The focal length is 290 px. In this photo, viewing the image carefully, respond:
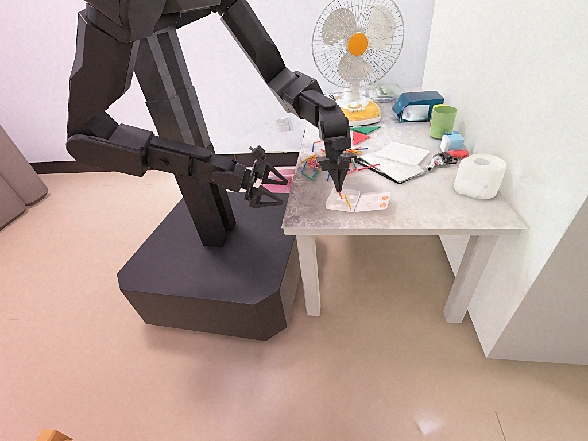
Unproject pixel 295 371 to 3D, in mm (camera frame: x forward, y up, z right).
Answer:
(948, -494, 5)

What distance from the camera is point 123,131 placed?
71.3 centimetres

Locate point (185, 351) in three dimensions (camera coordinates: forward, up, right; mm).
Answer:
(1045, -472, -391)

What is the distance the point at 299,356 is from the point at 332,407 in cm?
18.3

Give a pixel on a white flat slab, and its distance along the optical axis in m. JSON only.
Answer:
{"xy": [390, 166], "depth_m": 0.968}

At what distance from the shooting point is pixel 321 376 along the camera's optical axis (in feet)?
3.042

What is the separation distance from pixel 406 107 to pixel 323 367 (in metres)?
1.064

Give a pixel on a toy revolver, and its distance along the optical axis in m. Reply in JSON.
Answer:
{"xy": [435, 157], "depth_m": 0.956}

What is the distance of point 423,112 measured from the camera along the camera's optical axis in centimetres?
122.2

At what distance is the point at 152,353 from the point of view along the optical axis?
1.053 m

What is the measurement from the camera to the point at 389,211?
2.636ft

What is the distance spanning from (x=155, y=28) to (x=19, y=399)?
1.240 m

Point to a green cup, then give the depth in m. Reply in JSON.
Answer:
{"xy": [448, 118], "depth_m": 1.047}

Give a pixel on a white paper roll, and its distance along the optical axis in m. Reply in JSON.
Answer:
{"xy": [471, 171], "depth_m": 0.781}

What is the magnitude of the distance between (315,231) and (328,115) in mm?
307

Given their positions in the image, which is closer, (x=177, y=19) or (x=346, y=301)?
(x=177, y=19)

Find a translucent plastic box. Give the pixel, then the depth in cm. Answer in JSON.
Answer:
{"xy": [341, 205], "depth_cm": 84.9}

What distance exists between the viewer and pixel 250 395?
2.977 ft

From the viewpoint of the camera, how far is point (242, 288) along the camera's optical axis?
926 millimetres

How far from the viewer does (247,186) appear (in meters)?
0.788
